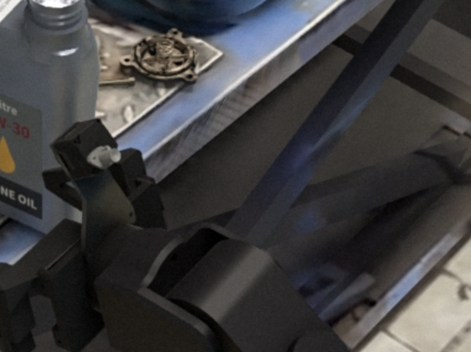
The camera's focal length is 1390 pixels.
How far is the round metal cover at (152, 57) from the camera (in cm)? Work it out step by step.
True span ~ 6.8 cm
Edges: (122, 57), (197, 57)
Apparent span = 197 - 122 = 75 px
Depth = focal length * true span / apparent span = 1390 * 6.8 / 75 = 126.0 cm
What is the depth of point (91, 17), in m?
1.315
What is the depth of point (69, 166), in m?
0.794
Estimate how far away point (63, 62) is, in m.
0.988
